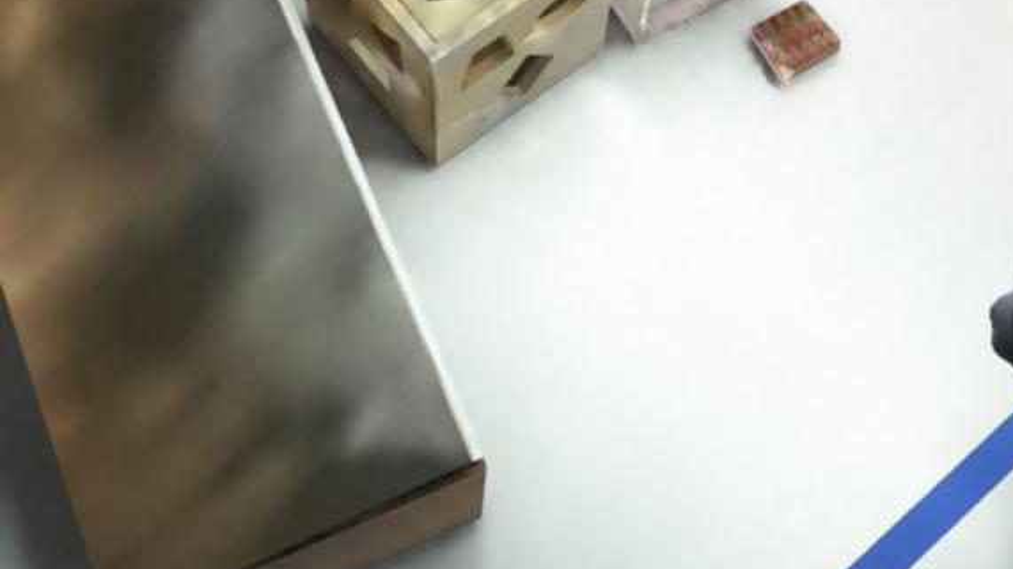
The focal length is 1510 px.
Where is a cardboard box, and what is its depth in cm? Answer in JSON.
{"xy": [291, 440], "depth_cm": 75.0}
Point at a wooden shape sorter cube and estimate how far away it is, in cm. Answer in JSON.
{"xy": [550, 34], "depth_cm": 92.6}
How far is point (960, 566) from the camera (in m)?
0.883
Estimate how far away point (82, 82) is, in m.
0.828
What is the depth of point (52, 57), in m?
0.835
